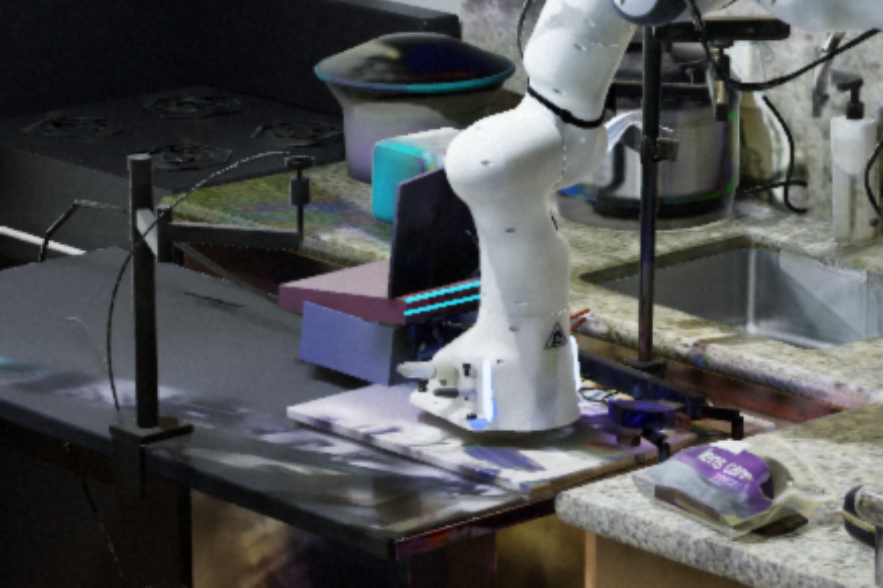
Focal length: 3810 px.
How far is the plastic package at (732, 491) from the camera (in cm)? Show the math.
True size ≈ 19.0 cm
Endpoints: (661, 503), (824, 476)
Apparent size = √((824 − 661)² + (503 − 476)²) = 165 px
Depth = focal length × true size ÷ apparent size = 3810 × 19.0 ÷ 165 = 438.7 cm
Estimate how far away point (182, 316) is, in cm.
530.6
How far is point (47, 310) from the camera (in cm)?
533.4
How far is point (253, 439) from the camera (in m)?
4.742
